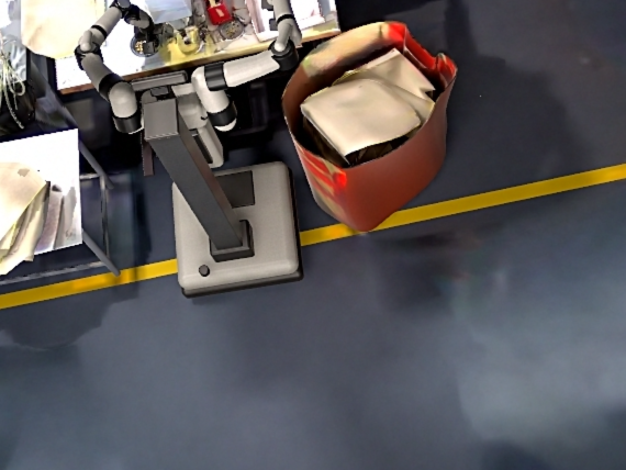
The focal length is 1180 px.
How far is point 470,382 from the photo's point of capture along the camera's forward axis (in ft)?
14.489

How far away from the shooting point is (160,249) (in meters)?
4.829

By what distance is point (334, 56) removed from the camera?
14.936 ft

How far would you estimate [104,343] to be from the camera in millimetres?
4711

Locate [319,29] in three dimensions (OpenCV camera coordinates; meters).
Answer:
(0.022, -0.741, 4.244)

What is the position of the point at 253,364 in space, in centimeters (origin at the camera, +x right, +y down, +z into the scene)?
(-23.3, 50.2, 457.9)

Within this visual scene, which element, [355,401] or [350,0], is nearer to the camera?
[355,401]

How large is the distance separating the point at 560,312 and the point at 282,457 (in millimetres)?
1185

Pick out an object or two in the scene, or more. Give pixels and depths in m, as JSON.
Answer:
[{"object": "flat beige packet", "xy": [381, 69], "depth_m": 4.530}]

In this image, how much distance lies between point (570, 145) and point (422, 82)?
2.353 ft

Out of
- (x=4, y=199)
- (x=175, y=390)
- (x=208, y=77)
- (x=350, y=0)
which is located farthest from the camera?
(x=350, y=0)

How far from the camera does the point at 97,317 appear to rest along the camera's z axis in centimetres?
475.8

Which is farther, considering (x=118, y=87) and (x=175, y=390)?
(x=175, y=390)

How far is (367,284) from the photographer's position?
462.9cm

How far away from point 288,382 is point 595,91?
171.5cm

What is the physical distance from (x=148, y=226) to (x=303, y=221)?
65.0cm

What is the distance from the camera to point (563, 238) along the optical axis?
4.573 metres

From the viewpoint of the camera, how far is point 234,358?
4.600 m
